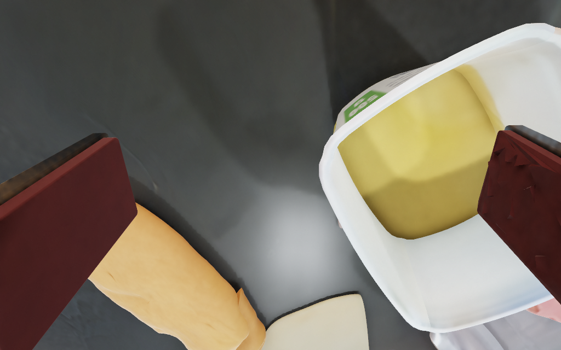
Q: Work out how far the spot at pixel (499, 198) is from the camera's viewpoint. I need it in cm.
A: 7.1
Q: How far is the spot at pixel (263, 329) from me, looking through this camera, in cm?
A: 26.2
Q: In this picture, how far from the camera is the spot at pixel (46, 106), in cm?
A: 19.5
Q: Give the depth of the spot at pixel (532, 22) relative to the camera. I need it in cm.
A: 16.7
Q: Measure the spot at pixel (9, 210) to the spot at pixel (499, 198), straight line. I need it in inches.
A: 3.5
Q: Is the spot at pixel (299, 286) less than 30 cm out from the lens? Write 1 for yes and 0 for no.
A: 1
